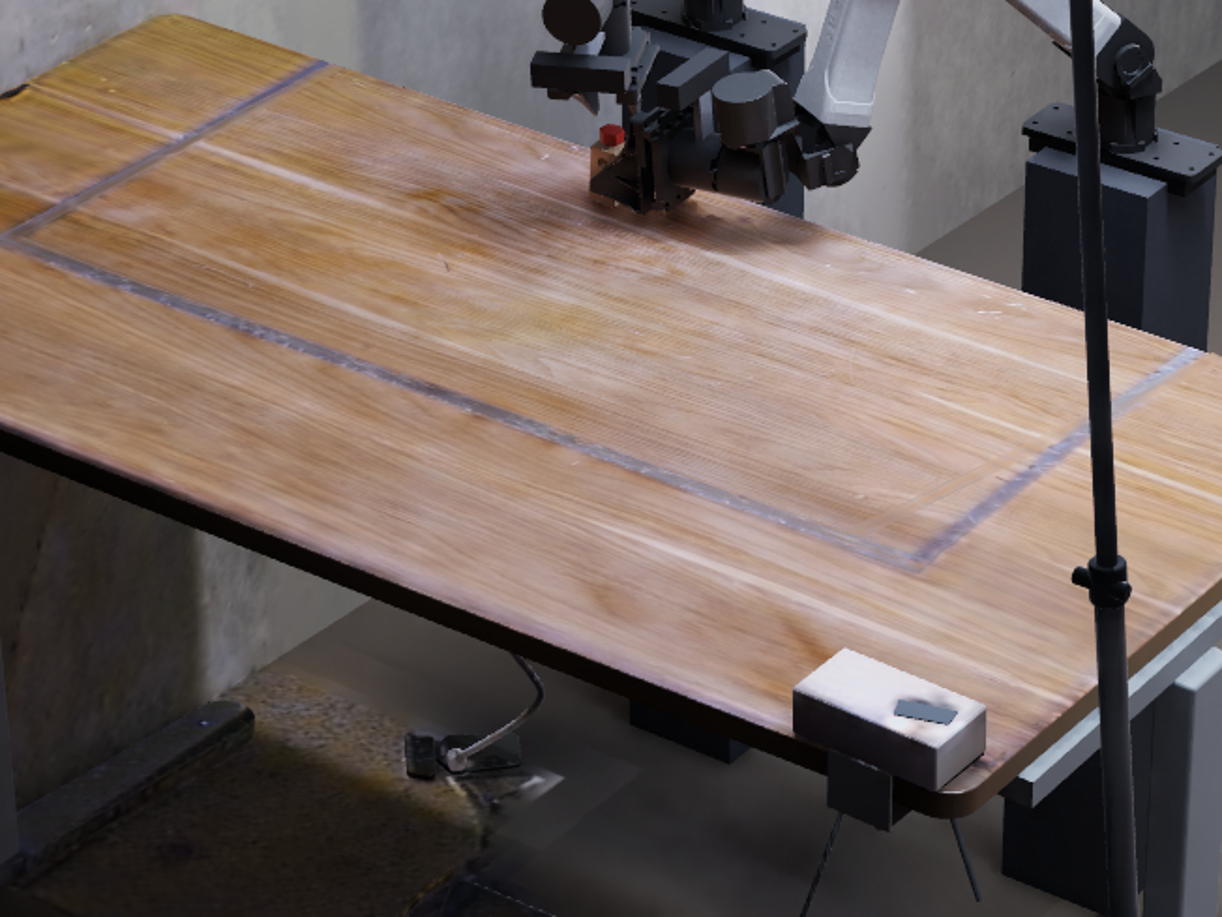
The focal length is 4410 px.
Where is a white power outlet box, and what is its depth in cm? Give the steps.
Location: (924, 719)
Endpoints: (800, 682), (981, 757)
Span in the image = √((981 − 800)² + (757 − 682)²) = 196 px
Physical span ≈ 15.3 cm
Distance = focal length × physical span / span in the image = 4410 × 15.3 / 196 = 344.2 cm
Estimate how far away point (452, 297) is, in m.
4.138
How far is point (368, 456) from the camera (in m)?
3.878
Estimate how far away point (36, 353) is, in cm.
404.4
